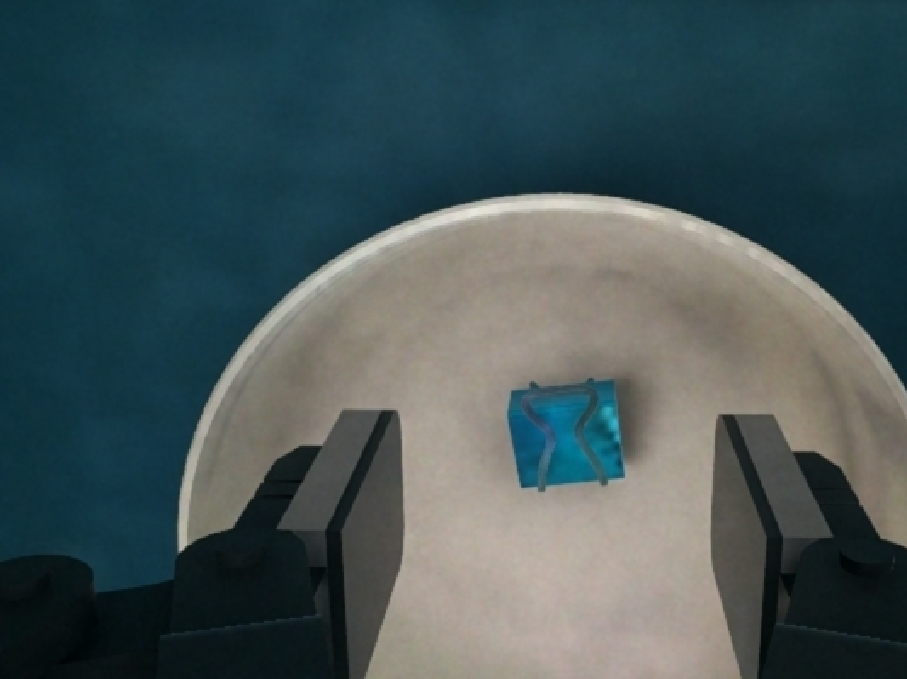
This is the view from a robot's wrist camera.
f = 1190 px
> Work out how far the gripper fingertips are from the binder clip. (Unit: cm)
Close to 7.1 cm.
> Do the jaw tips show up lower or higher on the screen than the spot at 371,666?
The jaw tips are higher in the photo.
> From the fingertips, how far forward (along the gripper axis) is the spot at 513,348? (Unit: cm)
7.6 cm forward.
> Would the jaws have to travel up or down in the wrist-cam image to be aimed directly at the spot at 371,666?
Down, in the image.
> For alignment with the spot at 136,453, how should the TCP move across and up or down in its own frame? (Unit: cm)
Move the gripper 8.7 cm left and 3.1 cm down.
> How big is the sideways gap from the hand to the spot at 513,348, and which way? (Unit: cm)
0.9 cm left, more or less.
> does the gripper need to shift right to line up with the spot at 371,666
No.
